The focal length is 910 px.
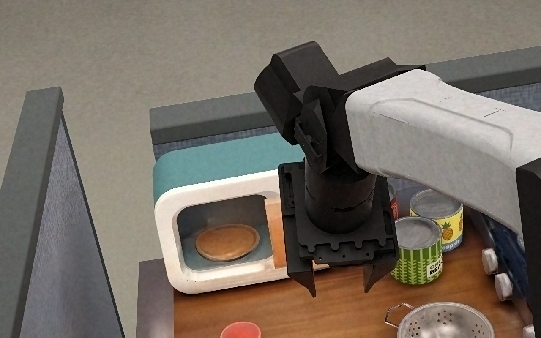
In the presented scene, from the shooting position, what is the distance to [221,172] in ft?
3.380

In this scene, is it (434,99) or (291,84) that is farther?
(291,84)

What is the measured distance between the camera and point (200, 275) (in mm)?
1078

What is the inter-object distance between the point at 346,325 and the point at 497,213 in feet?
1.803

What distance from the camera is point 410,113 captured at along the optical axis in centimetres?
54.3

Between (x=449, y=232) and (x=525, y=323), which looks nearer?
(x=525, y=323)

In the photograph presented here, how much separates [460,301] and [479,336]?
0.273ft

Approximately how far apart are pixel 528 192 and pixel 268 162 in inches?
24.48

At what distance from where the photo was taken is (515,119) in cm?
49.1

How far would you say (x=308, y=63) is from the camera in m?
0.694

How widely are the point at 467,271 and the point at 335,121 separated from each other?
520 millimetres

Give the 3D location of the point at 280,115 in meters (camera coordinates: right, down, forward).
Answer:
(0.008, -0.041, 0.706)

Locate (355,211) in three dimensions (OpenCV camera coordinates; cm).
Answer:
(6.8, 3.4, 72.4)

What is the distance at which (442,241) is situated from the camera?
1094 millimetres

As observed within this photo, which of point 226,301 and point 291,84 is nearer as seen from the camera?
point 291,84

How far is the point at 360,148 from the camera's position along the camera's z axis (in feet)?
1.942

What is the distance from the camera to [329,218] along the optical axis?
2.411 feet
